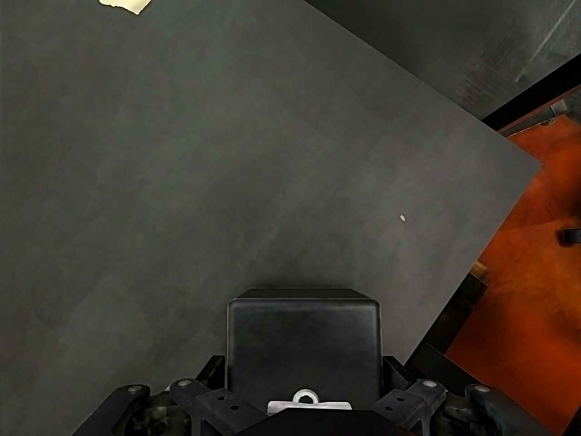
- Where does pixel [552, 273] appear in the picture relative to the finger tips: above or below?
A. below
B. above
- B
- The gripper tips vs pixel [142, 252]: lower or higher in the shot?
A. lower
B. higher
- A
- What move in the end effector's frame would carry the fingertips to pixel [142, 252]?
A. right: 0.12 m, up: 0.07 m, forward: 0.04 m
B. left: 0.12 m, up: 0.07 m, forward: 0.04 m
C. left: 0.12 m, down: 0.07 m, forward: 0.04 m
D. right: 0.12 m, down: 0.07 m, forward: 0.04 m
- B
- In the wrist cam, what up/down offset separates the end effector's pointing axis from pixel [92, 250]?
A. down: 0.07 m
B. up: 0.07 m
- B
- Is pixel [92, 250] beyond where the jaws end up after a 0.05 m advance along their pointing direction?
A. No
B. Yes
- A
